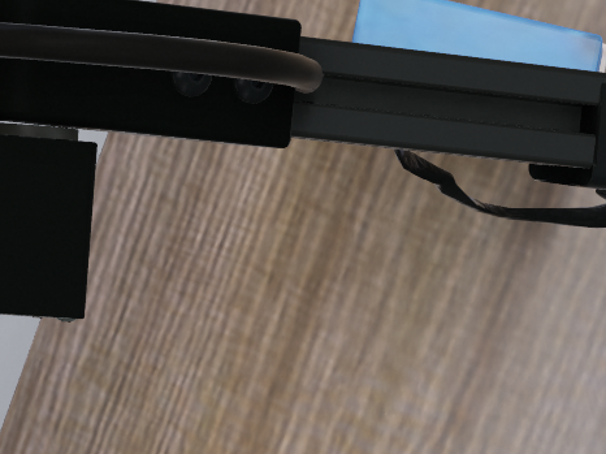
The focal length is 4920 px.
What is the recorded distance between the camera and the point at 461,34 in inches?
46.62

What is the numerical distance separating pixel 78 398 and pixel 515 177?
0.13 m

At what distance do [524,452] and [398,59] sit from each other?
11.99 inches

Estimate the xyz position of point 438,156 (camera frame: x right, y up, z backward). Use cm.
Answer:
(3.5, 1.8, -127.4)

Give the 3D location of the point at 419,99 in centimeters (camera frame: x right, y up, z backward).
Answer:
(2.3, 2.6, -99.3)

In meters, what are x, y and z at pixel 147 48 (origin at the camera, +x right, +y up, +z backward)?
(-0.028, 0.033, -0.902)

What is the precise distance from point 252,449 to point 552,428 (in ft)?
0.26

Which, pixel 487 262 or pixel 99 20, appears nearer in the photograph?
pixel 99 20

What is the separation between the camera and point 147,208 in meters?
1.28

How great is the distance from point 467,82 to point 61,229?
0.10m

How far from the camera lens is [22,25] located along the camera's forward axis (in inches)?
35.48

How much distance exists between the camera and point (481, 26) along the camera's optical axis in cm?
118.4

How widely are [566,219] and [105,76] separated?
16.6cm

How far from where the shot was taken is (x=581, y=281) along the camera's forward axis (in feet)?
4.17

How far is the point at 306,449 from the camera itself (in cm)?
127.4

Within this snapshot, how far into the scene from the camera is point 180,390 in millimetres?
1277

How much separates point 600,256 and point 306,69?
34.5cm

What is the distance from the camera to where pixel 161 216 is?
4.194ft

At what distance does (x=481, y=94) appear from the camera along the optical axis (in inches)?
39.39
